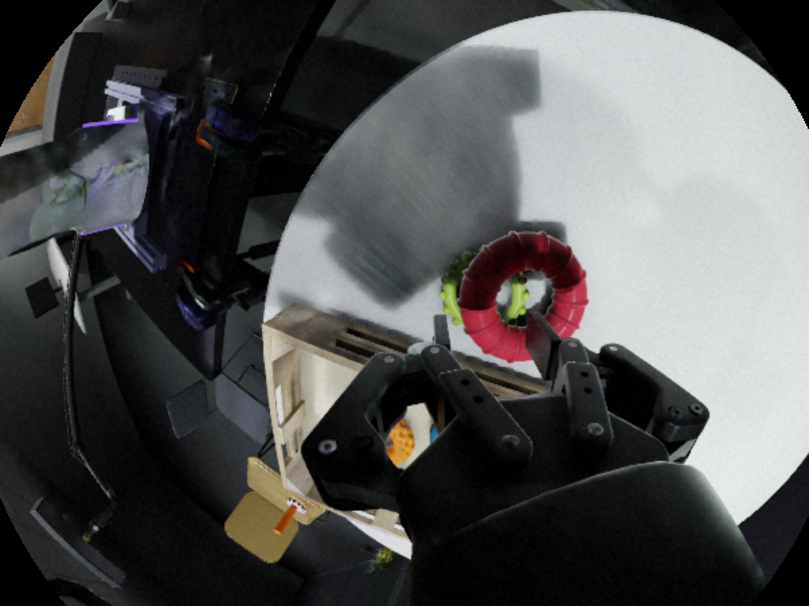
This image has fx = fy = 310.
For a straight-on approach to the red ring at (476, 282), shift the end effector 0.5 centimetres to the left and 1.7 centimetres up.
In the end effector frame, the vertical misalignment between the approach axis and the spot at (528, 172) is 8.9 centimetres up.
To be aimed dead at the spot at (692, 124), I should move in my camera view up.
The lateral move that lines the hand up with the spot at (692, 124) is 16.2 centimetres to the right.
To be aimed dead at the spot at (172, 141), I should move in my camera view up.
